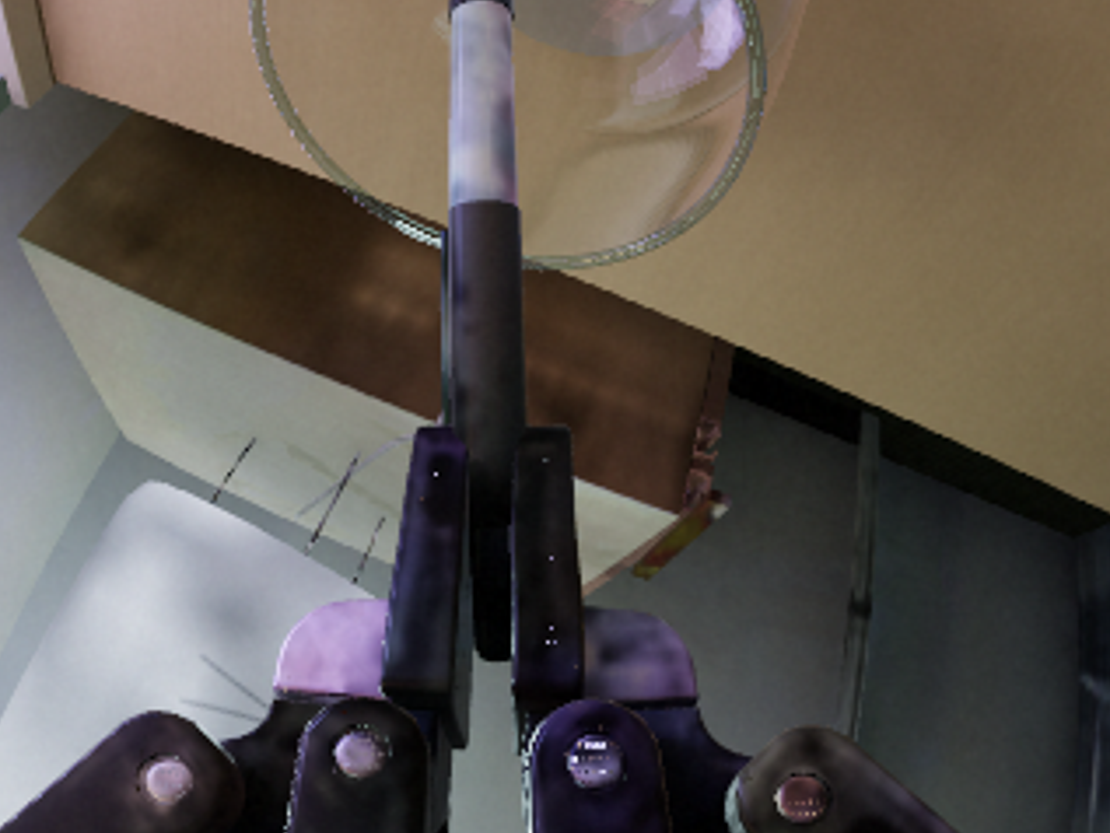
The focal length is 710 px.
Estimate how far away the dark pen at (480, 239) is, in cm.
9.1
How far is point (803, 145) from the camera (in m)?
0.190
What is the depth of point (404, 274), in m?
0.526
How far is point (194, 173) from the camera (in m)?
0.533
